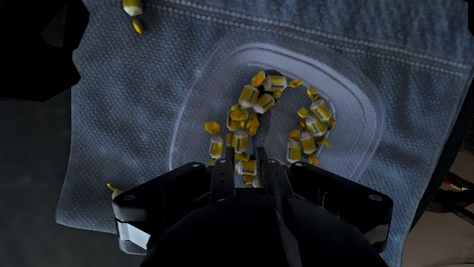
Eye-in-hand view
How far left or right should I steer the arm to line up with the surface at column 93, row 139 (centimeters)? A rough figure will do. Left 17 centimeters
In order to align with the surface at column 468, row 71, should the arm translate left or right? Right
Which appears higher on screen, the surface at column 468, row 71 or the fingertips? The surface at column 468, row 71
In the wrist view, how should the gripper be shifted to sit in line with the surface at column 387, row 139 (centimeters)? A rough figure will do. Right 16 centimeters / up 0 centimeters
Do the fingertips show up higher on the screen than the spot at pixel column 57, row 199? Yes
